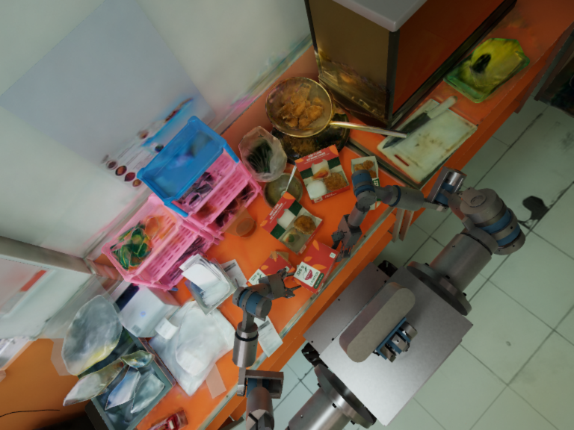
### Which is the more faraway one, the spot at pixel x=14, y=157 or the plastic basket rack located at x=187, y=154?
The plastic basket rack located at x=187, y=154 is the more distant one.

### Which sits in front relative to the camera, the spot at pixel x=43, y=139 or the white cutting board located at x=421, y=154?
Pretty sure it's the spot at pixel x=43, y=139.

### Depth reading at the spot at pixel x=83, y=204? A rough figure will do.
I'd estimate 4ft.

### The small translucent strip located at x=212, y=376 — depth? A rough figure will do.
5ft or so.

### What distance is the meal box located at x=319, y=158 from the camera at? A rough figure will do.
Around 5ft.

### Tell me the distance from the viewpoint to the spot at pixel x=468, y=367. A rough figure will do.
It's roughly 6ft from the lens.

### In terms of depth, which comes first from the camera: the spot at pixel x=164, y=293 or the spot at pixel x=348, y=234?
That's the spot at pixel x=348, y=234.

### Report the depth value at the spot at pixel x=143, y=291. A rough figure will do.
Looks like 5ft.

